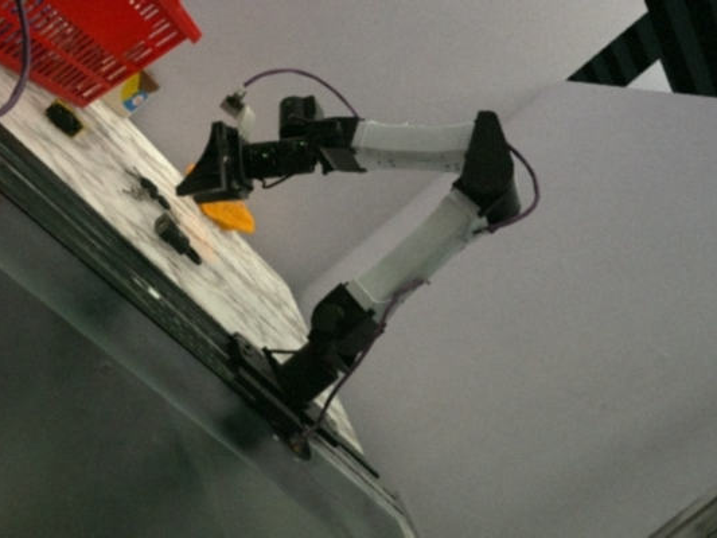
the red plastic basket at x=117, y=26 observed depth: 815 mm
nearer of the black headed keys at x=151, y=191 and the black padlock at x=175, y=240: the black padlock
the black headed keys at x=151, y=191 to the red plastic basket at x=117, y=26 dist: 254 mm
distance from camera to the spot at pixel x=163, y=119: 1313 mm
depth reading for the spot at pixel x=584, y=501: 742 mm
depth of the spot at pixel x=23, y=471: 288 mm
